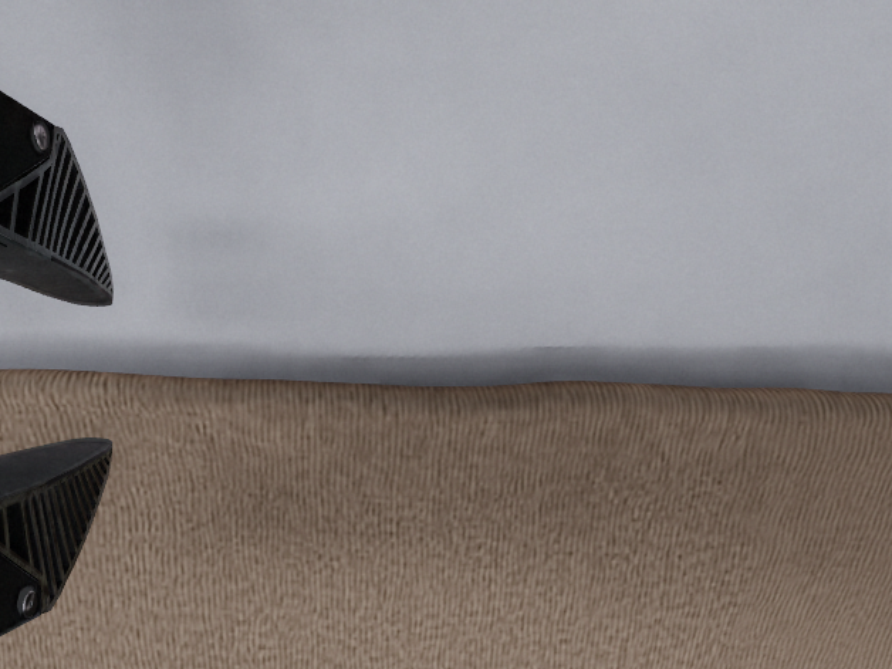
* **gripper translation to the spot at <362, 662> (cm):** right 6, down 10, forward 8
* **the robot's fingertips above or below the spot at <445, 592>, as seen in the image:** above
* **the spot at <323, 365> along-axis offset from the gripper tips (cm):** 5
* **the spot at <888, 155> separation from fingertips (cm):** 23
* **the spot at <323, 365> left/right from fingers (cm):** right 5
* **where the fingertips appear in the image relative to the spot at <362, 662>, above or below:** above
